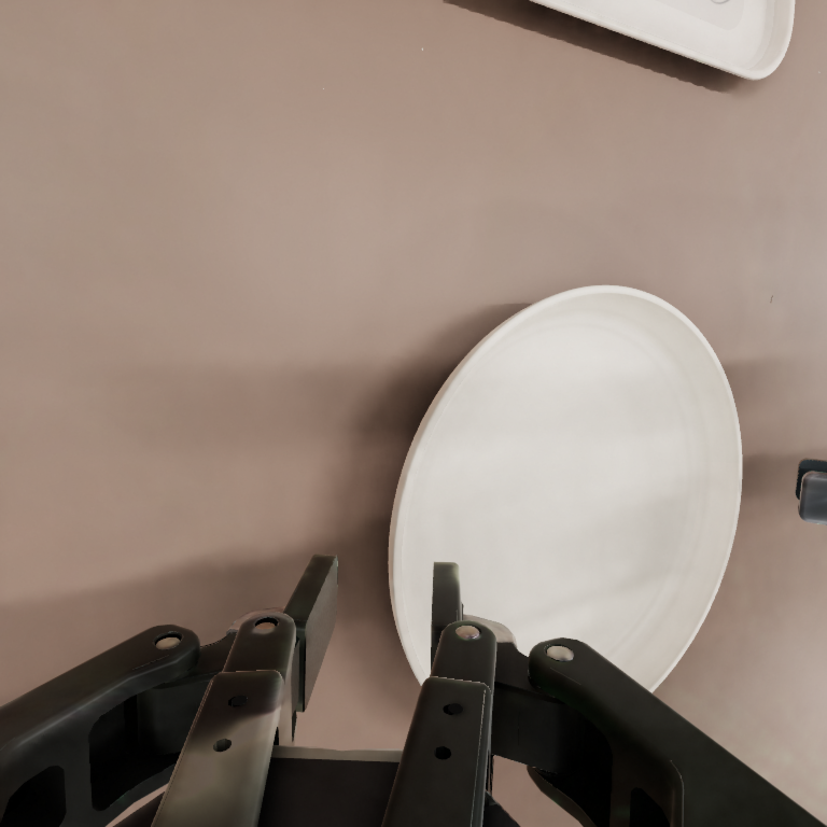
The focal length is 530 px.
Compared with the jaws, pixel [163, 88] is off to the left.
To be in line with pixel [820, 494], the fingertips should slide 0.187 meters right.
Pixel [641, 654] is located 0.176 meters from the end effector's fingertips.
Along the tool axis, pixel [163, 88] sits beyond the tool tip by 0.017 meters.
For the fingertips to be even with pixel [820, 494], the arm must advance 0.089 meters.
Looking through the wrist camera, the vertical separation between the gripper's forward line and pixel [820, 494] is 0.006 meters up.
